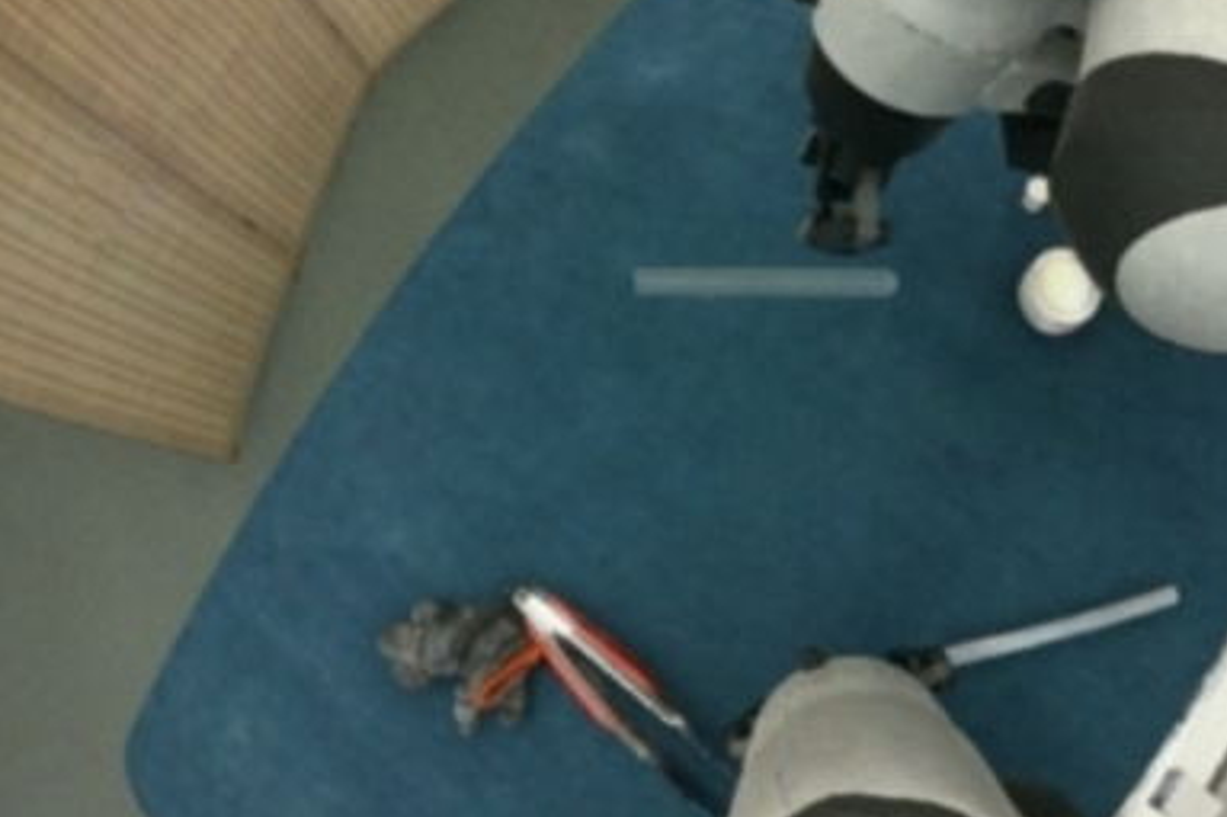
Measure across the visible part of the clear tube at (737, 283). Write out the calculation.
Actual span ≈ 19.7 cm
Opposite edges: (635, 283), (897, 283)
Span in pixels = 897 − 635 = 262 px
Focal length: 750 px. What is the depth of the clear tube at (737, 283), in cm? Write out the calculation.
Depth = focal length × actual span ÷ span in pixels = 750 × 19.7 ÷ 262 = 56.4 cm
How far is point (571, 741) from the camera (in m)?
0.500
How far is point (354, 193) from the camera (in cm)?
156.4
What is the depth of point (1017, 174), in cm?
56.7
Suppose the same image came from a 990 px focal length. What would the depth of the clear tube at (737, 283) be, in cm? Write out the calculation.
Depth = focal length × actual span ÷ span in pixels = 990 × 19.7 ÷ 262 = 74.4 cm
